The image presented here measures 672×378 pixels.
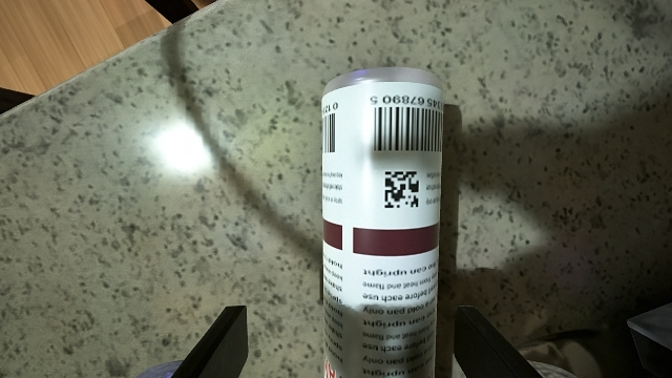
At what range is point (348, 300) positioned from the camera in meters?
0.103

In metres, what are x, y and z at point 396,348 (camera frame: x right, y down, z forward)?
(0.023, 0.061, 0.099)

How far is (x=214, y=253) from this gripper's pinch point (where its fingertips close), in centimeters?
8.7

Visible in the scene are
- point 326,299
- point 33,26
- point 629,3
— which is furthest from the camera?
point 33,26

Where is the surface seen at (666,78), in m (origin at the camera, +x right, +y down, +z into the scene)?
(0.180, -0.060, 0.140)

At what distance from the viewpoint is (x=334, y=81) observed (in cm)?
10.2

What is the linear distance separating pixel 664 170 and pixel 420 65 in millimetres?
150

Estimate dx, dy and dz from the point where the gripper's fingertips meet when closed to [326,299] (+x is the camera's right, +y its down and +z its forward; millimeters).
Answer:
(-10, -3, 4)

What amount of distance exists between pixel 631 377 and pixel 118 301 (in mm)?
313

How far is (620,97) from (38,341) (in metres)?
0.366

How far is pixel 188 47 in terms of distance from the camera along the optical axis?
0.140 meters

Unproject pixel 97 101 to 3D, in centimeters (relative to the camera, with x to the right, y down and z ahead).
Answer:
(-13.3, -4.9, 14.3)

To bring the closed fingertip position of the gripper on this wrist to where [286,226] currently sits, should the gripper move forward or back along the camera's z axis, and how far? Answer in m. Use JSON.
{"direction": "forward", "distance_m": 0.037}

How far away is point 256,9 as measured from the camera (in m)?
0.138

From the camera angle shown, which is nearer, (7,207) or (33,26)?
(7,207)

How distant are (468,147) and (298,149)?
9.5 centimetres

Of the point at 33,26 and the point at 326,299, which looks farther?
the point at 33,26

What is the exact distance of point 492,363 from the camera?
75 millimetres

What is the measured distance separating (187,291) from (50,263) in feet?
0.267

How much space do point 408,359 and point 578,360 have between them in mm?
134

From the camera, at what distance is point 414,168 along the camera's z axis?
0.309 feet

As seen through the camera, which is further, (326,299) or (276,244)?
(276,244)

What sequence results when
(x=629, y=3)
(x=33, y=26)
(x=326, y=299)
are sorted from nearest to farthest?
(x=326, y=299)
(x=629, y=3)
(x=33, y=26)

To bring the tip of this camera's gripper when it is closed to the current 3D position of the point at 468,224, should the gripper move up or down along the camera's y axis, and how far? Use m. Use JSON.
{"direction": "up", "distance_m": 0.033}

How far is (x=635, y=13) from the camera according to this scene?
137 mm

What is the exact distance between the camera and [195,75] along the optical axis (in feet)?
0.464

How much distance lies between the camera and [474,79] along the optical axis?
5.54 inches
